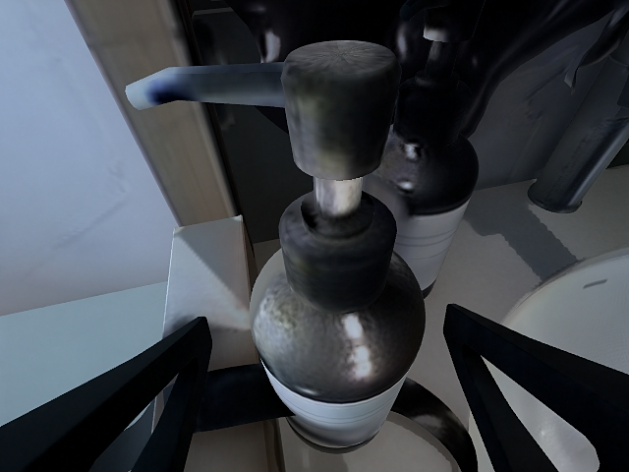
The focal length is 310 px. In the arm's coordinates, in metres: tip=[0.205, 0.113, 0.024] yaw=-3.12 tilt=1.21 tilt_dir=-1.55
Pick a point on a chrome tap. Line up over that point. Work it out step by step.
Chrome tap: pixel (594, 121)
Spot straight below the gripper: (328, 393)
Error right in the image ≈ 0.201 m
Error up in the image ≈ 0.148 m
Image right, in the arm's axes = (cos(yaw), sin(yaw)) = (cos(-3.12), sin(-3.12)) = (-1.000, -0.022)
Image up, in the arm's axes = (-sin(yaw), cos(yaw)) = (0.022, -1.000)
Move = error right · image right + error up · image up = 0.201 · (-1.000, -0.022) + 0.148 · (0.022, -1.000) = (-0.198, -0.152) m
Target = tip + move = (0.205, 0.113) + (-0.198, -0.152) = (0.007, -0.039) m
Length of the move = √((-0.198)² + (-0.152)²) = 0.250 m
Lined up before the move (within 0.02 m)? 0.250 ≥ 0.02, so no
